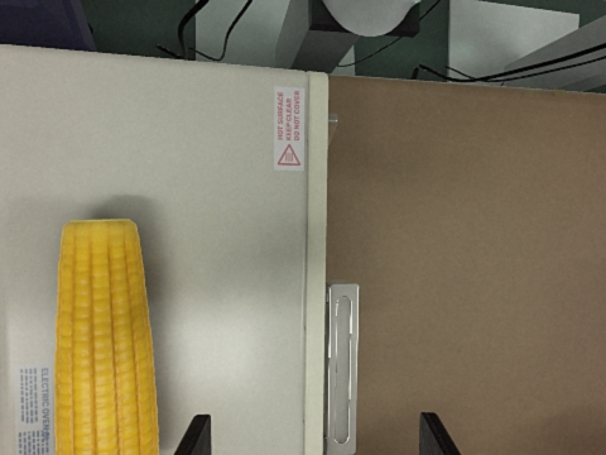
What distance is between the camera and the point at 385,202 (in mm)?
484

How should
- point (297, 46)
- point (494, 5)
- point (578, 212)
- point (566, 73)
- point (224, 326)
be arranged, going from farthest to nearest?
point (494, 5)
point (566, 73)
point (297, 46)
point (578, 212)
point (224, 326)

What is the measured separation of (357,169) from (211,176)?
0.263 m

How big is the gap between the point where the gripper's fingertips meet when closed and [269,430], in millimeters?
111

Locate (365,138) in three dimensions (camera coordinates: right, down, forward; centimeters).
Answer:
(7.7, -10.9, 47.5)

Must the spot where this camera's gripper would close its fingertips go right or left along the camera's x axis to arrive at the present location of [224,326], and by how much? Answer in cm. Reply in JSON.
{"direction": "left", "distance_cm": 5.7}

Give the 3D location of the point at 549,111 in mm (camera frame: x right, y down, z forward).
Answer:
(336, -157, 523)

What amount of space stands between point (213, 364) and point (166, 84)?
180 millimetres

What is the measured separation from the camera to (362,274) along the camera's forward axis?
0.484 meters

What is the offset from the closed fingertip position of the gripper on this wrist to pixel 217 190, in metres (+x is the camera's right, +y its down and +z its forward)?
(-0.060, -0.107, 0.078)

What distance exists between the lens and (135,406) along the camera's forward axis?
206mm

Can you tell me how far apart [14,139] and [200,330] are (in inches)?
6.11

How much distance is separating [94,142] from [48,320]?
0.359 ft

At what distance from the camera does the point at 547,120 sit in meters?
0.523

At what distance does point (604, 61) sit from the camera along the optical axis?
0.960m

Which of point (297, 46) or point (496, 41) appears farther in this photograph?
point (496, 41)

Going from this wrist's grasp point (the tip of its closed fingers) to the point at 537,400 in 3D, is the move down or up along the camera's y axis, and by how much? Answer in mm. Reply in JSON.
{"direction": "down", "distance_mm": 160}

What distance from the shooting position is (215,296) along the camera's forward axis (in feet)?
0.827

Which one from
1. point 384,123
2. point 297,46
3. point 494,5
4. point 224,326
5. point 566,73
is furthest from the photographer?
point 494,5

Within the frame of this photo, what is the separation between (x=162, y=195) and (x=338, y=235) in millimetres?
269

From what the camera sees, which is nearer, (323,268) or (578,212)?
(323,268)

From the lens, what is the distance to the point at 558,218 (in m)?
0.535

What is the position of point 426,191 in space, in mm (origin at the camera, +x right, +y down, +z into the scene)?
(157, -46, 494)

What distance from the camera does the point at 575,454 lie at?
562 mm

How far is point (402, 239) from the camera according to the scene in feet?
1.612

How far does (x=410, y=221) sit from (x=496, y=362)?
23.3 cm

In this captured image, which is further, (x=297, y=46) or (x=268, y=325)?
(x=297, y=46)
